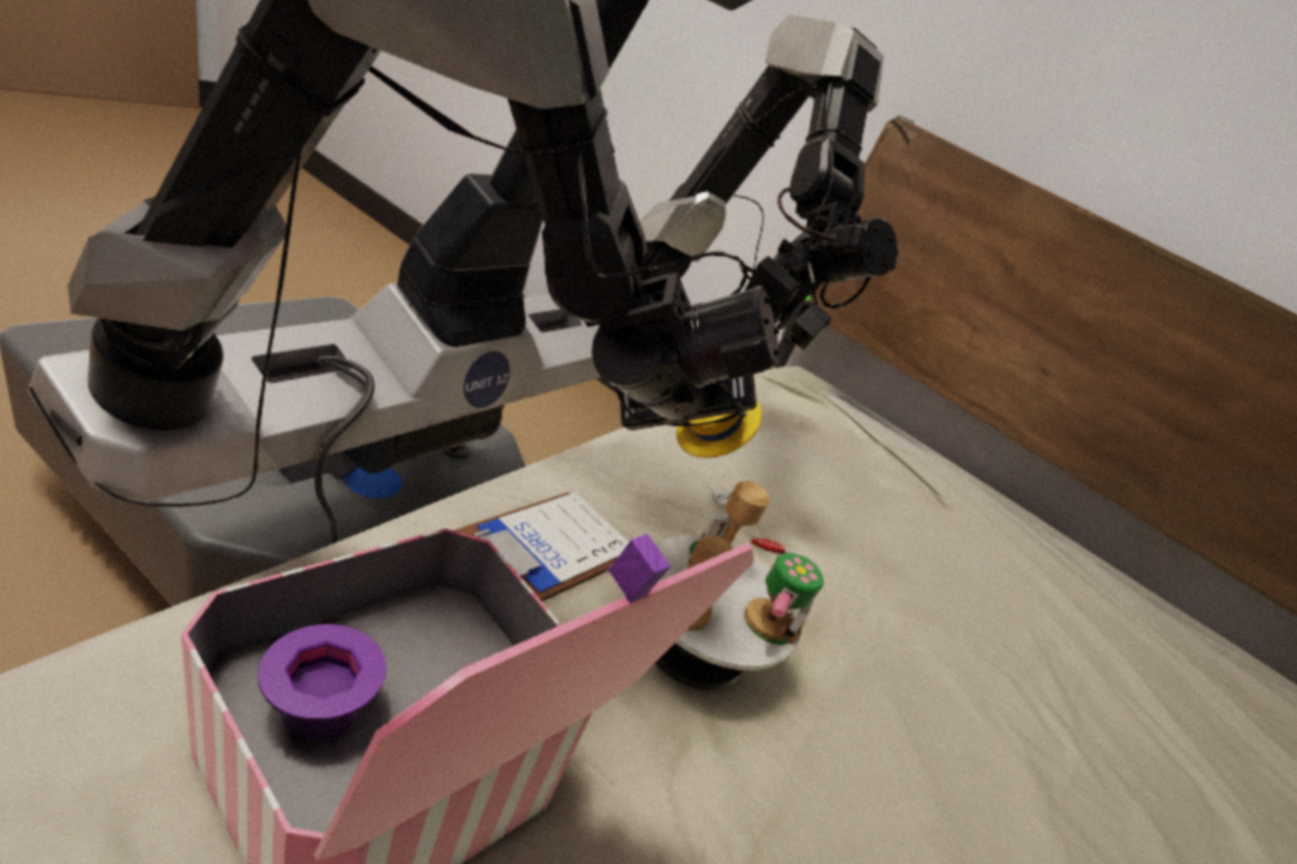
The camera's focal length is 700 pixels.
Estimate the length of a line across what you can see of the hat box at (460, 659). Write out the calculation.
Physical size: about 23.2 cm
Edges: (385, 545), (551, 796)
Apparent size = sqrt((551 - 385)^2 + (796 - 545)^2) = 301 px
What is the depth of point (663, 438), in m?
1.09
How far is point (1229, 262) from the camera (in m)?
1.20
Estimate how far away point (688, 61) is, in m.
1.57
